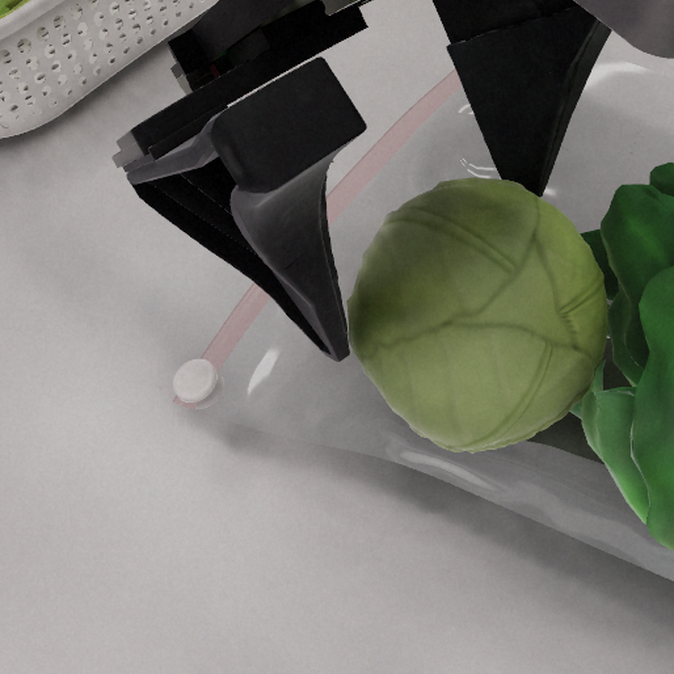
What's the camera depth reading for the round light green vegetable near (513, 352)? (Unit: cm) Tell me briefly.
Around 18.3cm.
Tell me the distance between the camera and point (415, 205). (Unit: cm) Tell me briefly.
Close to 20.1cm.
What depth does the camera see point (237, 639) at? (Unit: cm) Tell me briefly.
About 21.3cm from the camera.
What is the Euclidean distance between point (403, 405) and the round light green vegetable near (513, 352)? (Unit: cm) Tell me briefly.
approx 3.8cm
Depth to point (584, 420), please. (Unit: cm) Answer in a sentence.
It's roughly 20.5cm from the lens.
